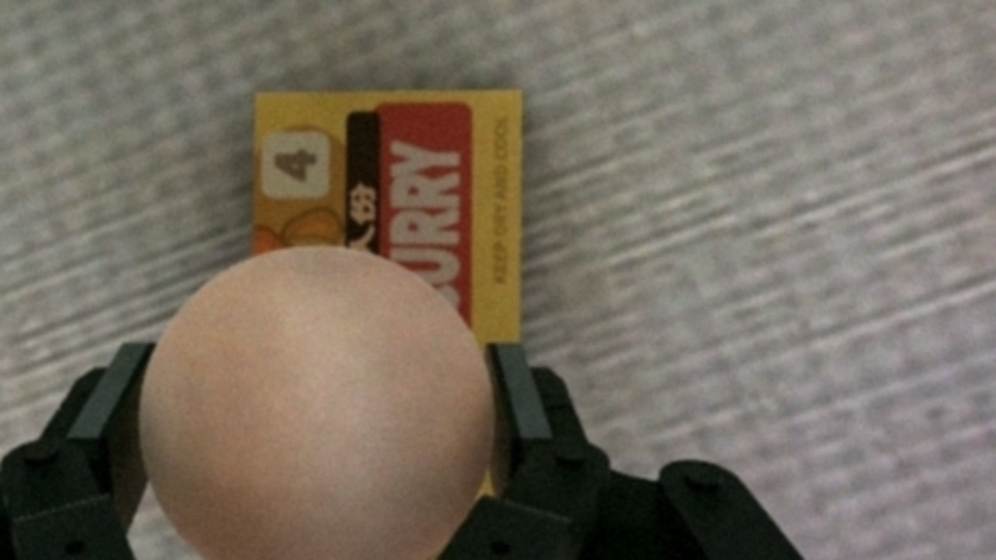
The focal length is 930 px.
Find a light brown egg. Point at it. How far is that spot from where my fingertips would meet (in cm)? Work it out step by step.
Where the fingertips would meet: pixel (323, 387), depth ≈ 18.4 cm
Light brown egg: pixel (381, 451), depth ≈ 14.2 cm
Forward = object depth − fingertip depth = 14.2 − 18.4 = -4.2 cm
Right of the fingertips ≈ 1.1 cm
Down from the fingertips ≈ 0.1 cm
Distance = √(forward² + right² + down²) = √((-4.2)² + 1.1² + 0.1²) = 4.3 cm
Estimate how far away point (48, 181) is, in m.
0.271
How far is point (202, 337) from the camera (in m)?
0.152
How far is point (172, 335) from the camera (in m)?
0.159
